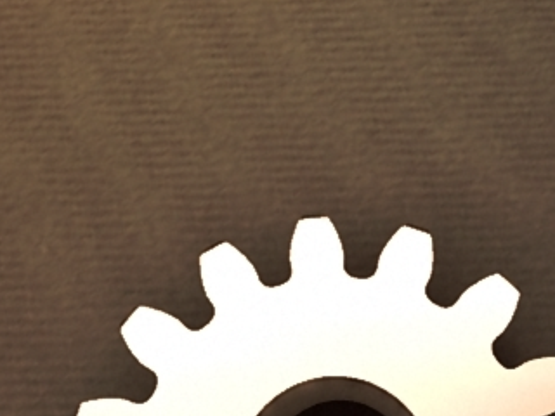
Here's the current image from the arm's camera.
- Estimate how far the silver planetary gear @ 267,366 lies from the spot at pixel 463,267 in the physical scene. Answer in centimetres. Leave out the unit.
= 3.4
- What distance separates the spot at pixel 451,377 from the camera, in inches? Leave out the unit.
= 3.0
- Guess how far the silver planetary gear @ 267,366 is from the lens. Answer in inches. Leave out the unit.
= 3.1
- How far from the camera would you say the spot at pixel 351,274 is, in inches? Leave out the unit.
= 4.2
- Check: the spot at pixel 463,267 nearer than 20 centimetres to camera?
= yes
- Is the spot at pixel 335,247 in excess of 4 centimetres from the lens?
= yes
